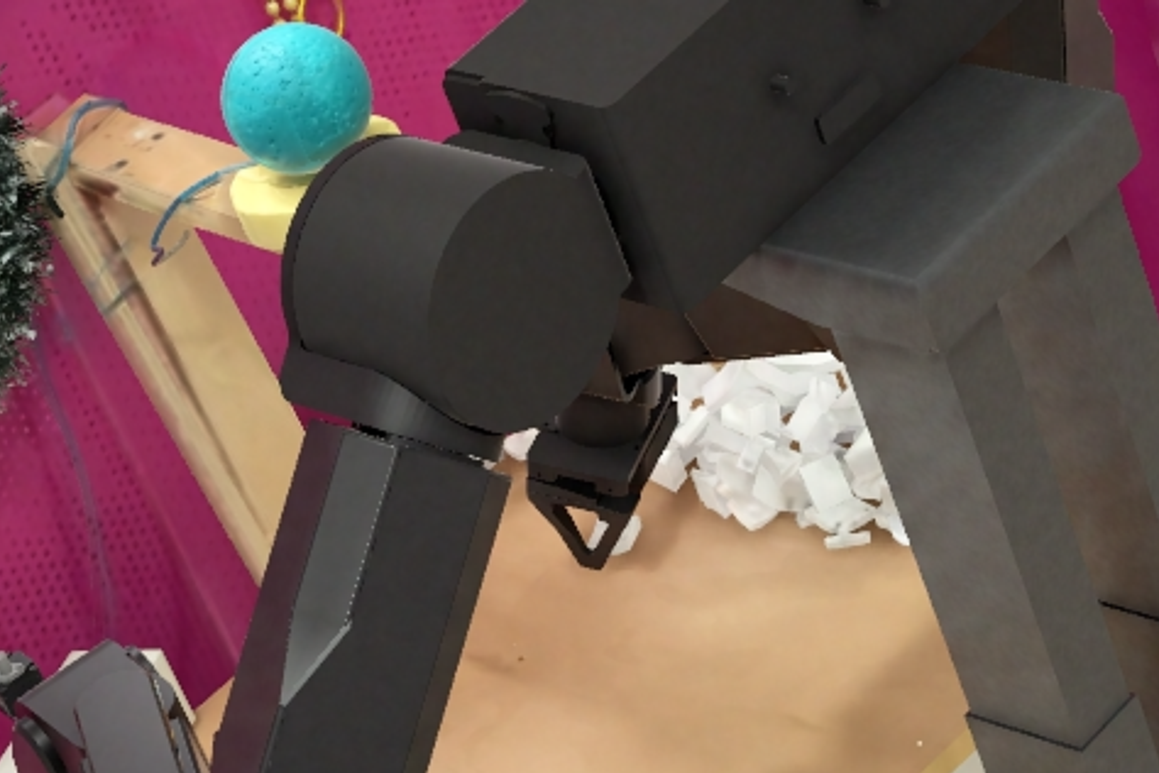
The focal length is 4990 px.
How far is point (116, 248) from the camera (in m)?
3.023
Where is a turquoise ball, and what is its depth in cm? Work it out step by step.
Location: (294, 111)
Edge pixels: (234, 141), (355, 51)
Apparent size = √((355 - 234)² + (141 - 51)²) = 151 px
Actual size ≈ 8.5 cm
Depth = focal length × actual size / apparent size = 4990 × 8.5 / 151 = 280.9 cm
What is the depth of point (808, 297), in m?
2.304
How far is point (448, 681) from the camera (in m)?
2.252
